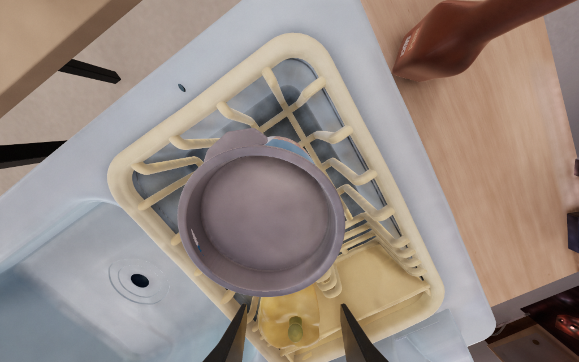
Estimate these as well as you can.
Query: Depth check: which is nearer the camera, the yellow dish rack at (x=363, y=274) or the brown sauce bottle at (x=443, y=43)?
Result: The brown sauce bottle, by the look of it.
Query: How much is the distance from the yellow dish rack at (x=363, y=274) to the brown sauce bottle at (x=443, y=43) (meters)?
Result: Best guess: 0.158 m.
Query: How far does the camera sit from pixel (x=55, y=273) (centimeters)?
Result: Approximately 19.5 cm.
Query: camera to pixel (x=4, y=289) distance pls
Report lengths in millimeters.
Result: I'd estimate 181 mm.
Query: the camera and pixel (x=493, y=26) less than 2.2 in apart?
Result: No.
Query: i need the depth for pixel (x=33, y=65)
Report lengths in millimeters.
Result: Estimated at 193 mm.
